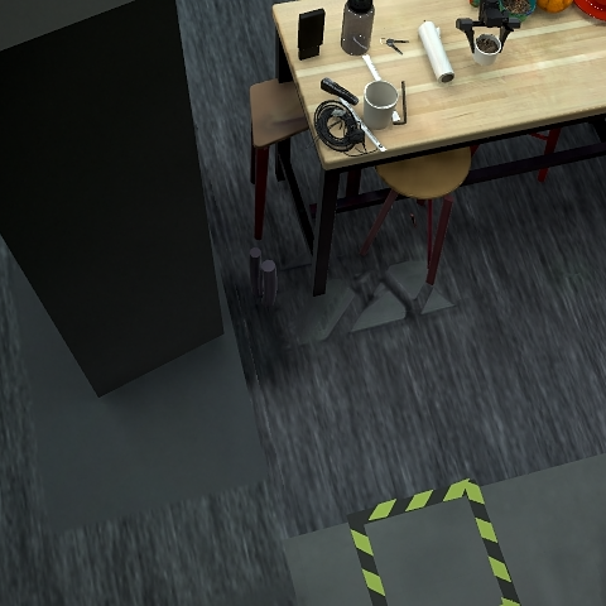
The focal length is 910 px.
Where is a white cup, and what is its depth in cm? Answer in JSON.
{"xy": [486, 56], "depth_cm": 272.6}
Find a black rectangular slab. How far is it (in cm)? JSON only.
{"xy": [306, 44], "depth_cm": 270.2}
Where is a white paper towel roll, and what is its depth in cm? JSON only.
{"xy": [431, 41], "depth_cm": 279.1}
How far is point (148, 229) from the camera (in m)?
2.454
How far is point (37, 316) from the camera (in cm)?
335.4
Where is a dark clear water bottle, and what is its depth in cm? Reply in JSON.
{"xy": [354, 34], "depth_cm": 270.5}
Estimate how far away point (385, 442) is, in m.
3.321
